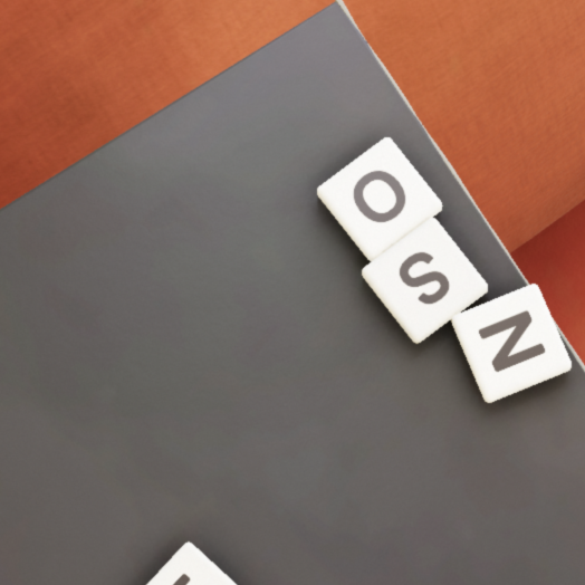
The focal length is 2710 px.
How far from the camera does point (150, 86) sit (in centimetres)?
80.0

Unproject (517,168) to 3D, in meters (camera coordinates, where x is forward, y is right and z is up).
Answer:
(0.953, 0.079, 0.044)

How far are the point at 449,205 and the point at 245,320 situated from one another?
4.8 cm

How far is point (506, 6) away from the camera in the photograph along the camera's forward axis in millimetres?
867

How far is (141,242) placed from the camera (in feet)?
1.831

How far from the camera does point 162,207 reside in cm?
55.9

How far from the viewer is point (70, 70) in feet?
2.550

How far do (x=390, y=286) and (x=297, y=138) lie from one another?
0.038 metres

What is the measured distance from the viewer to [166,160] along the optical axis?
1.842 ft

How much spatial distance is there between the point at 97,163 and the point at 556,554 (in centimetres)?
12.4

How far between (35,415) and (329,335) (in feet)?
0.203

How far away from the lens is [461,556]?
0.542m

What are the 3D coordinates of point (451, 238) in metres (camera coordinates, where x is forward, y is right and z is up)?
(0.556, 0.033, 0.011)

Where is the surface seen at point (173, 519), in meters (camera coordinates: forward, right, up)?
(0.546, -0.024, -0.046)

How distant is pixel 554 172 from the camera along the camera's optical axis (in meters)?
0.974

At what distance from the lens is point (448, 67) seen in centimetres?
87.6

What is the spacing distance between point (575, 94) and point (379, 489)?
41.3cm
